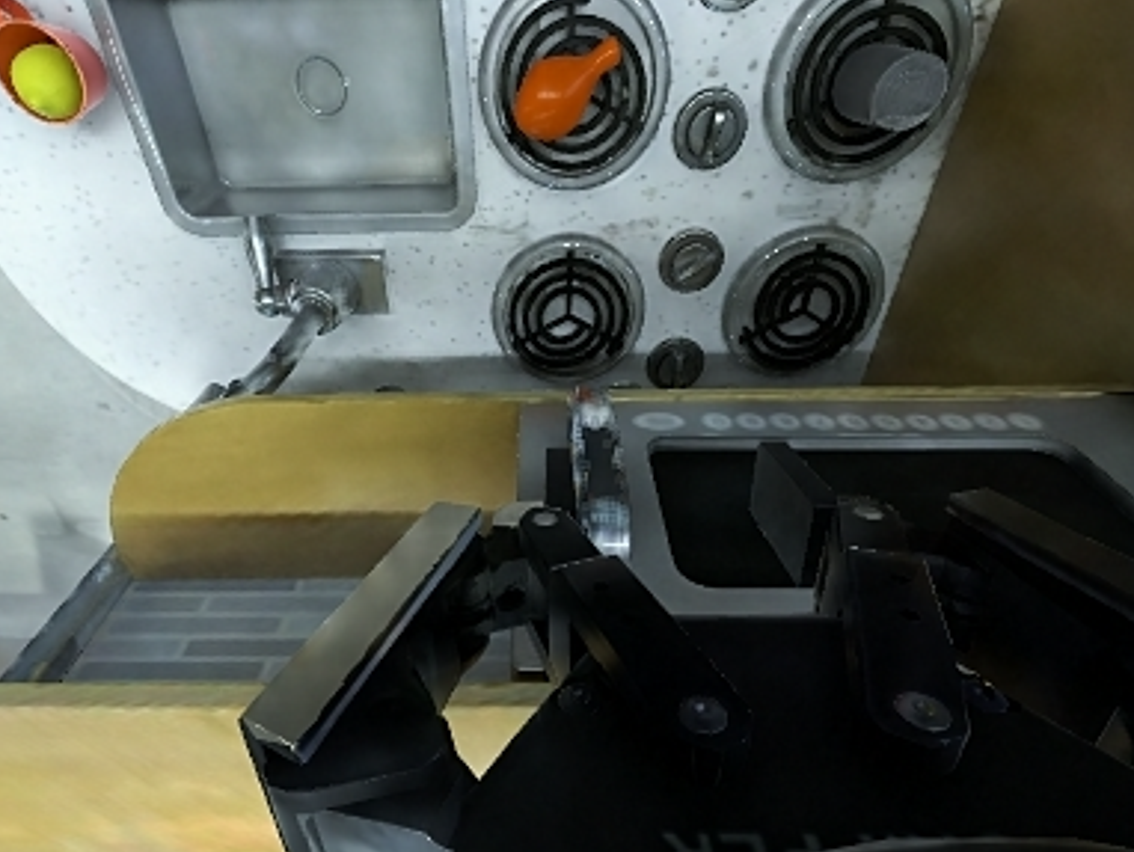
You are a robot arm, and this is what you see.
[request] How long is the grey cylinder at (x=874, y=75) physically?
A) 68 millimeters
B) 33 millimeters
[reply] A) 68 millimeters
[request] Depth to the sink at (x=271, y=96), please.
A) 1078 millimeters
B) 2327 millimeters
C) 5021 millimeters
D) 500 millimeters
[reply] D) 500 millimeters
